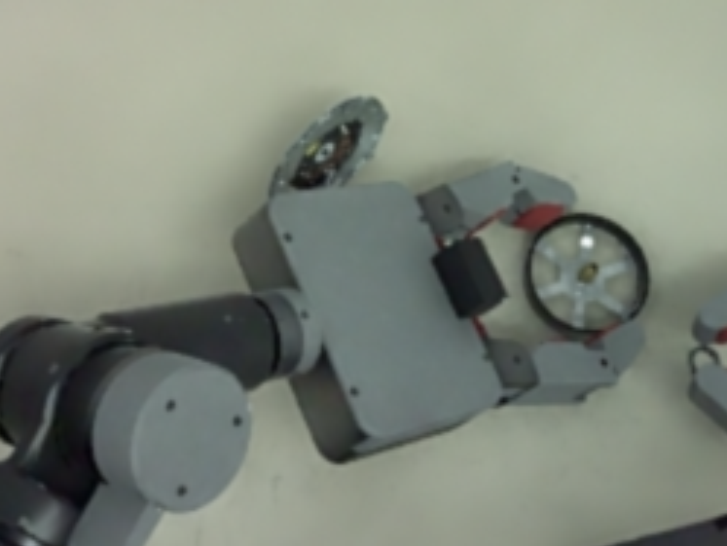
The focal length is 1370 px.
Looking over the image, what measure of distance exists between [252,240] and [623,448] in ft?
1.019

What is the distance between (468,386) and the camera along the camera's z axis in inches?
29.84

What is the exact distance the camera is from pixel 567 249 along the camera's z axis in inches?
37.04

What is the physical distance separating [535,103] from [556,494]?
0.279m

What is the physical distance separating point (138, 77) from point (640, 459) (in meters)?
0.426

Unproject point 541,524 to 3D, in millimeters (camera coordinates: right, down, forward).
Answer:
(114, 160, 878)

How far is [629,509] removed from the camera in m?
0.888

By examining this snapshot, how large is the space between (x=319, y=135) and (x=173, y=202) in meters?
0.135

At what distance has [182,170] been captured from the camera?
3.032 feet

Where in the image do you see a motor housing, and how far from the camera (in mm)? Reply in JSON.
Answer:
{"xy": [331, 138], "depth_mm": 854}

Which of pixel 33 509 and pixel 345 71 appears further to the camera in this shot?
pixel 345 71

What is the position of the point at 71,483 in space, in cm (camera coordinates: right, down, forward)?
(-11.9, 8.5, 56.8)

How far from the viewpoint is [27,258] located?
892 millimetres

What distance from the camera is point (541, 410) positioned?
90.2 cm

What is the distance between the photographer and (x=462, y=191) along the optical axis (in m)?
0.839

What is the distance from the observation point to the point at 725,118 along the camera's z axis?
0.990 meters

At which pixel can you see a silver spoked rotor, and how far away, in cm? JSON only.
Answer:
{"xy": [591, 284], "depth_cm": 91.9}
